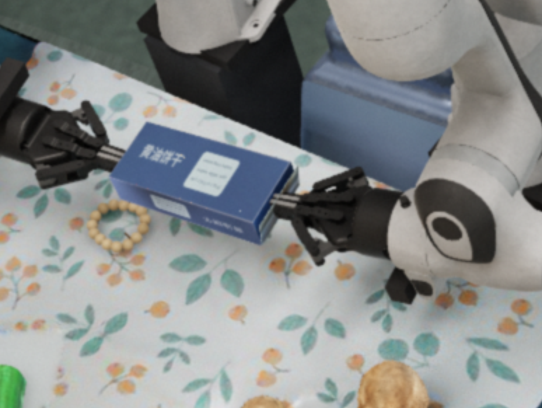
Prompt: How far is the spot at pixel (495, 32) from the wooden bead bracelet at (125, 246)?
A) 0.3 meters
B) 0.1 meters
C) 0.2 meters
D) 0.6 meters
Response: D

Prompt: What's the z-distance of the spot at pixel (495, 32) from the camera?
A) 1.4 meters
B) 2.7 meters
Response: A

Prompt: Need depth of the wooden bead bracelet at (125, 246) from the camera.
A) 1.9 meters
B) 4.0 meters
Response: A

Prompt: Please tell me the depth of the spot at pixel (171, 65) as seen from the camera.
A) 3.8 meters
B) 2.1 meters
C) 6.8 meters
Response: B

